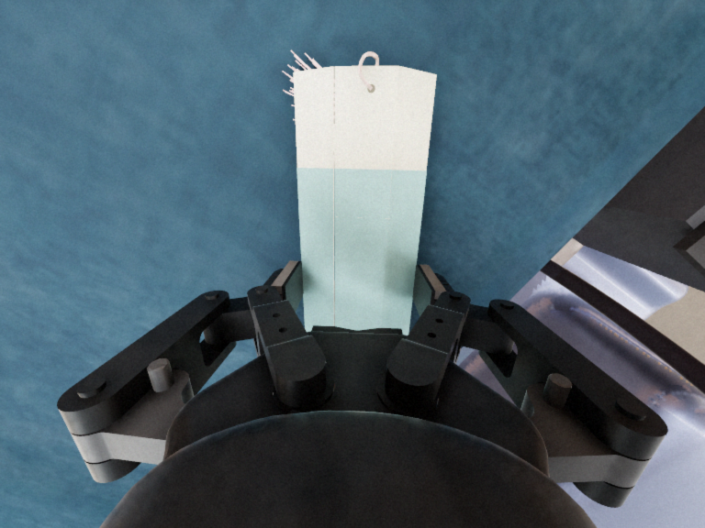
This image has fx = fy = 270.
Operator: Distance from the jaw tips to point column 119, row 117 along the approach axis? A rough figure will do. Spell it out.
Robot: one inch
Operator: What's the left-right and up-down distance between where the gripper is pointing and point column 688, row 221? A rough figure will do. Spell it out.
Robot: right nine inches and up one inch
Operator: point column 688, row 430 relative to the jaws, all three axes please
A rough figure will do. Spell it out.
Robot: right ten inches, down five inches and forward one inch
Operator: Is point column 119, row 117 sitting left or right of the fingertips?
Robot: left
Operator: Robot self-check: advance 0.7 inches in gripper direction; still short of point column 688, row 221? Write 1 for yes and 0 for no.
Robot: 1
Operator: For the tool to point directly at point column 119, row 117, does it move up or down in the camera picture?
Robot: up
